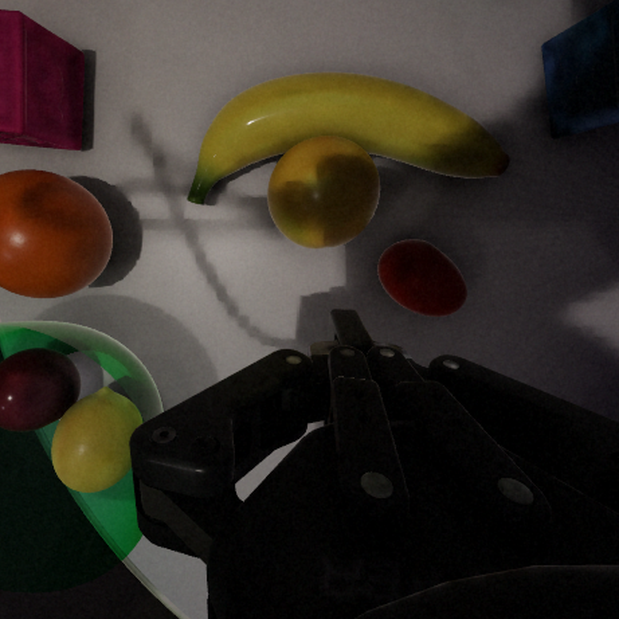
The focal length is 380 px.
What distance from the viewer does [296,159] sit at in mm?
191

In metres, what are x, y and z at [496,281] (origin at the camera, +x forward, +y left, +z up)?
(0.262, -0.119, 0.019)

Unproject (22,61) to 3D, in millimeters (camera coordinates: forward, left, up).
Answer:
(166, 139, 120)

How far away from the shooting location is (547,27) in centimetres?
23.0

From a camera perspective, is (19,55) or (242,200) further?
(242,200)

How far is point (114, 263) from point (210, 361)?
0.304 feet

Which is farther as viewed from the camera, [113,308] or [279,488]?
[113,308]

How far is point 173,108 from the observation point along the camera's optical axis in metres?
0.224

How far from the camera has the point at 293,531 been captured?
0.068 meters

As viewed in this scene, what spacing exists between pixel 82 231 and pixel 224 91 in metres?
0.120

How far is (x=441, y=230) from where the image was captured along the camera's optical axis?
0.827 feet

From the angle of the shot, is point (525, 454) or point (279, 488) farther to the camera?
point (525, 454)

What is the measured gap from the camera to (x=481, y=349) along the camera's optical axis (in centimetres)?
27.2

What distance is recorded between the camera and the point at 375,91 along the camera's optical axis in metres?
0.197

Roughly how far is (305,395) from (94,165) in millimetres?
211

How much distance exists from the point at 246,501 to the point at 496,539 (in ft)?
0.147

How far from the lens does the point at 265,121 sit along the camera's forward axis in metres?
0.198
